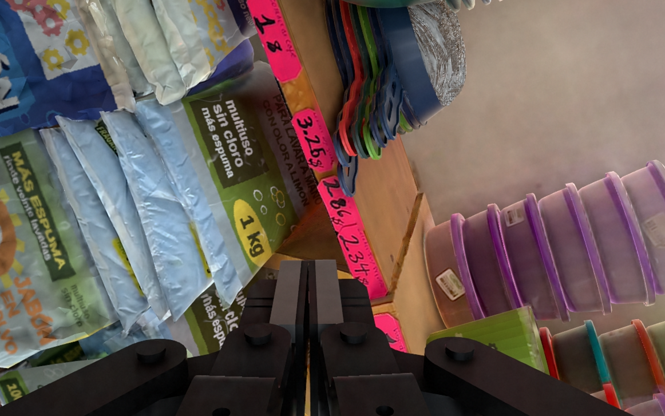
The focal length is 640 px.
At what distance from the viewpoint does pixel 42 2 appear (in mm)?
478

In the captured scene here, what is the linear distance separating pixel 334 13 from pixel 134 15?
0.527ft

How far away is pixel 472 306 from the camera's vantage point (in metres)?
0.60

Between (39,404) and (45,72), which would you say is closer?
(39,404)

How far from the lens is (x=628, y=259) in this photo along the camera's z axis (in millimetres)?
564

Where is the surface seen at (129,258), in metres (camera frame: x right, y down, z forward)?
(-0.166, 0.042, 0.524)

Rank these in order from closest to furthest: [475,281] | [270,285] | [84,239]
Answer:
[270,285] < [84,239] < [475,281]

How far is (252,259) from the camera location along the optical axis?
53.9 centimetres

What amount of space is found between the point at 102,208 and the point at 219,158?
103 mm

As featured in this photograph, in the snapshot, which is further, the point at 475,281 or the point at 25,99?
the point at 475,281

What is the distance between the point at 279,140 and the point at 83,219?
0.18 m

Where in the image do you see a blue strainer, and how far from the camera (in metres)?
[419, 104], 0.553 metres

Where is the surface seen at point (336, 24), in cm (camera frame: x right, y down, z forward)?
(0.3, -15.2, 53.3)

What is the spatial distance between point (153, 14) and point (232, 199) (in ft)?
0.50

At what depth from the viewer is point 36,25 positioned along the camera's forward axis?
1.592ft

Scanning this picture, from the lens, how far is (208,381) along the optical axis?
0.09 m

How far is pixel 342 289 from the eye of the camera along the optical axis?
0.15 m

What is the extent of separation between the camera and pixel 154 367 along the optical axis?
0.11m
